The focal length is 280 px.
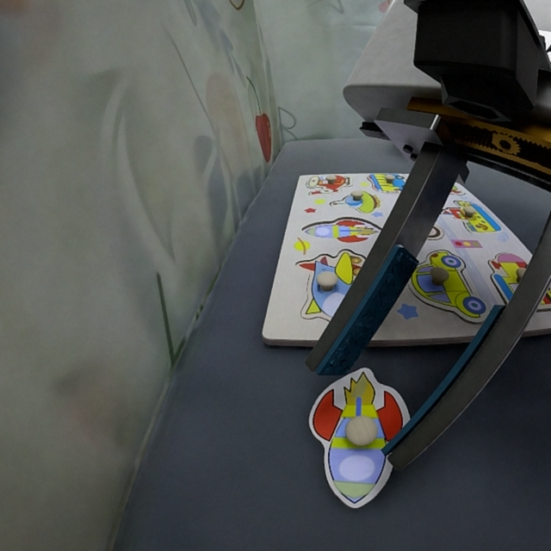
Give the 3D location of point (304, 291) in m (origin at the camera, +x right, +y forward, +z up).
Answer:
(0.018, 0.178, -0.010)

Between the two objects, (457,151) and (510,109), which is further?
(457,151)

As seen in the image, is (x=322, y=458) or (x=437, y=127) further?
(x=322, y=458)

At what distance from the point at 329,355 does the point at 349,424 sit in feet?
0.117

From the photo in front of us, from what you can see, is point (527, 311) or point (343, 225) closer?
point (527, 311)

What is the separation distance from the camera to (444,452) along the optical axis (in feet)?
0.298

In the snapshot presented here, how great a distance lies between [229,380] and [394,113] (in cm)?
14.2

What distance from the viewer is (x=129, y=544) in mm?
69

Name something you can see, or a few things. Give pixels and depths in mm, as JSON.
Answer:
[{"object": "pale wooden vehicle puzzle board", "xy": [325, 227], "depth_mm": 247}]

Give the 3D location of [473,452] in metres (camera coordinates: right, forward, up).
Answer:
(0.087, 0.086, -0.078)

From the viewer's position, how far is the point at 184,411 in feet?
0.415

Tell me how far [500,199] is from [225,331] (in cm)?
37.5

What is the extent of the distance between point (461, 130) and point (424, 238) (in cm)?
4.2

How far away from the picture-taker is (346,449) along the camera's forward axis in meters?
0.100

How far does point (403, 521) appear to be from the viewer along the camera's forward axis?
0.236ft

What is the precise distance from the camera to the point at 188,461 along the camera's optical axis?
0.104m

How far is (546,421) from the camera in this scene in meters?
0.082

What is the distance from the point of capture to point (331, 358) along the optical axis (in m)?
0.094
